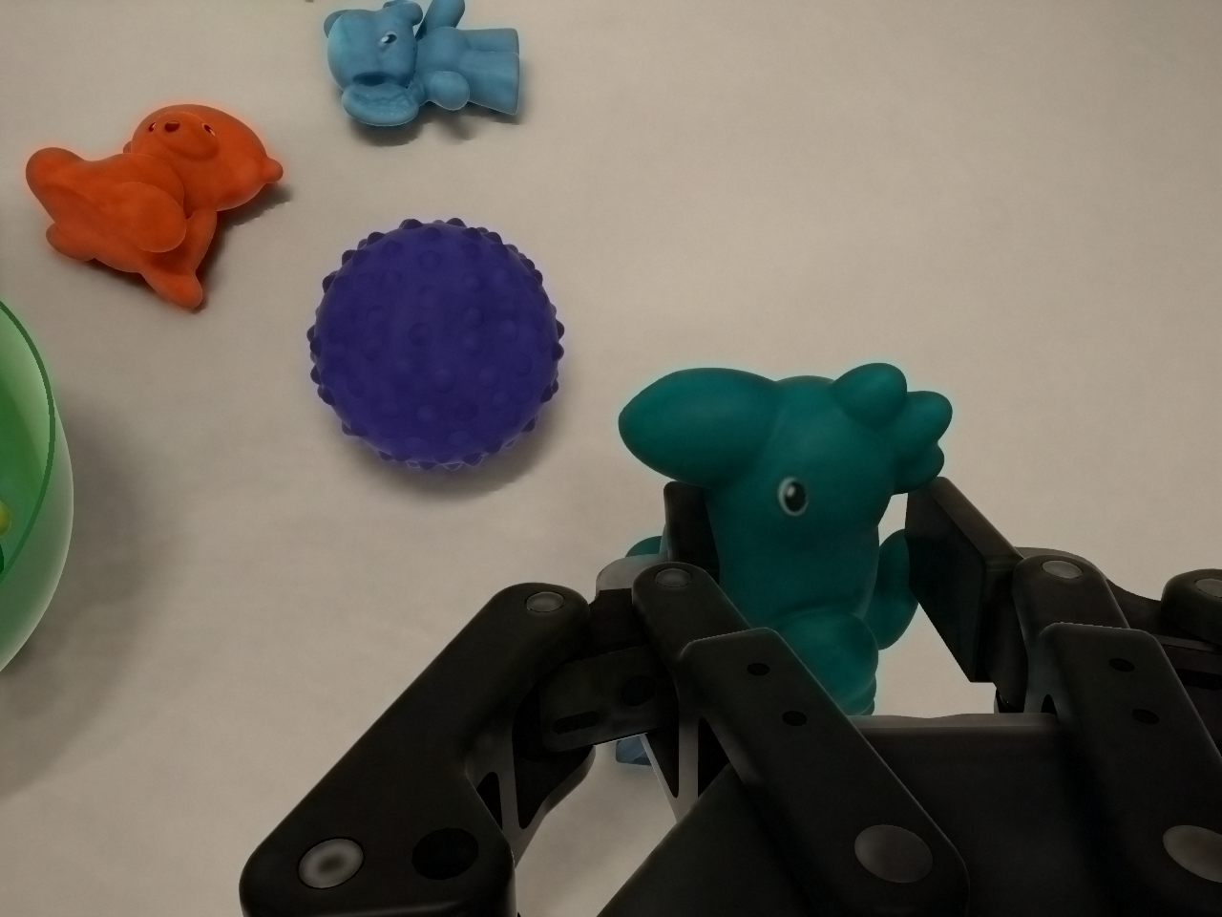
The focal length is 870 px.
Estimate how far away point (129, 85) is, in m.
0.39
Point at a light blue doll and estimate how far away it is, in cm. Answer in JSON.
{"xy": [451, 79], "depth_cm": 37.4}
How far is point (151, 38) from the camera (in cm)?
40.2
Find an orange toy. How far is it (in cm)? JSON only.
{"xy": [170, 159], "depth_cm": 33.2}
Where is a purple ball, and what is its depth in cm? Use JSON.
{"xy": [426, 387], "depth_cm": 26.5}
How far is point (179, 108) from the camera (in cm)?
34.0
